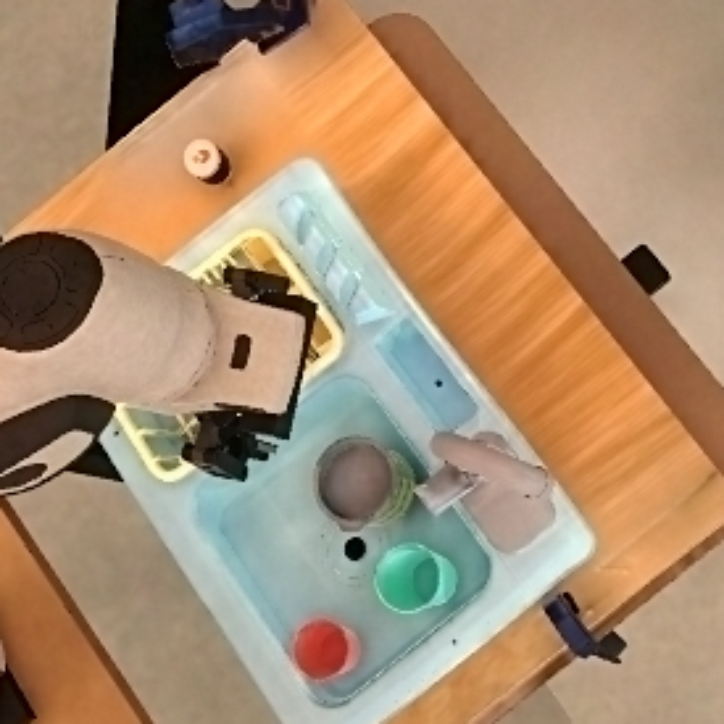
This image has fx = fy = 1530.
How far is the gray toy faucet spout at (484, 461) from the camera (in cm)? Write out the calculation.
True span ≈ 8.5 cm
Edge pixels: (431, 439), (552, 490)
Span in the image = sqrt((552 - 431)^2 + (490 - 439)^2) = 131 px
Depth = focal length * true span / span in the image = 1530 * 8.5 / 131 = 99.3 cm
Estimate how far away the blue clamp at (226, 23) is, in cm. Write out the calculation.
True span ≈ 12.7 cm
Edge pixels: (166, 35), (307, 8)
Span in the image = sqrt((307 - 166)^2 + (35 - 8)^2) = 144 px
Depth = focal length * true span / span in the image = 1530 * 12.7 / 144 = 134.9 cm
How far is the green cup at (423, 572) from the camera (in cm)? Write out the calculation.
True span ≈ 5.9 cm
Edge pixels: (376, 588), (451, 563)
Span in the image = sqrt((451 - 376)^2 + (588 - 563)^2) = 79 px
Depth = focal length * true span / span in the image = 1530 * 5.9 / 79 = 114.3 cm
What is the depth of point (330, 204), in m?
1.209
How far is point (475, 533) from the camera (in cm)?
112.7
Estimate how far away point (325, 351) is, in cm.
118.8
